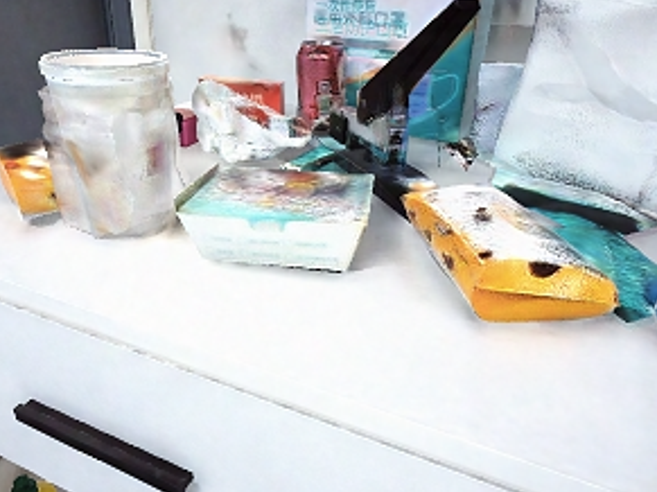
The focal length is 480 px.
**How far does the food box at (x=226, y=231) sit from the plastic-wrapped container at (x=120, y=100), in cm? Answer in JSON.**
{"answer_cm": 10.8}

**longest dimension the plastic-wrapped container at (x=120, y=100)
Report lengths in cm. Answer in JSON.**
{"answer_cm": 14.7}

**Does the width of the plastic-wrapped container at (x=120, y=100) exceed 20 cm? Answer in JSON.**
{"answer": false}

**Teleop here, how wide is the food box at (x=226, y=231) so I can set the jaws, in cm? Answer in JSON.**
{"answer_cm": 13.2}

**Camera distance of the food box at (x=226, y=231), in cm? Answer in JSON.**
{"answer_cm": 32.9}

